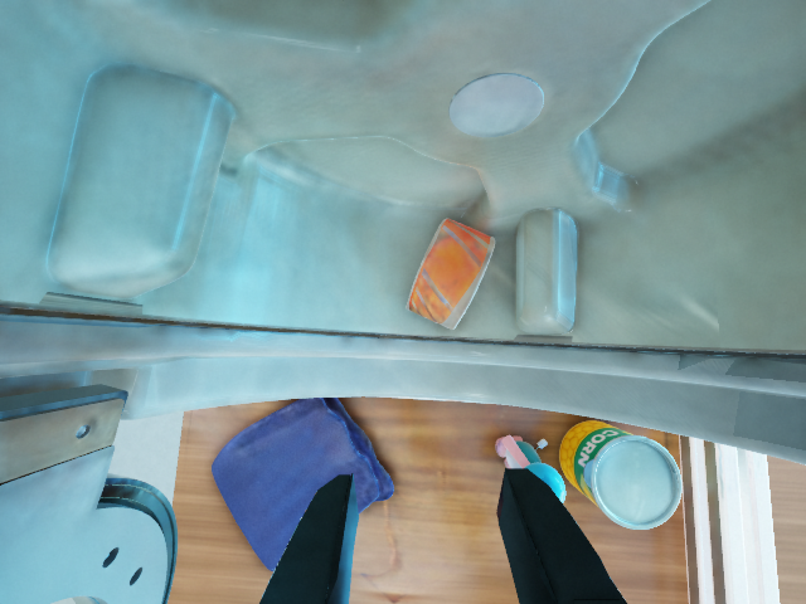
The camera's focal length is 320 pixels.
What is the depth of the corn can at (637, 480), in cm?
24.0
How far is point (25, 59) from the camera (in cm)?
7.1
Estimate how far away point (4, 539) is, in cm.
9.4
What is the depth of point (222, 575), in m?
0.28
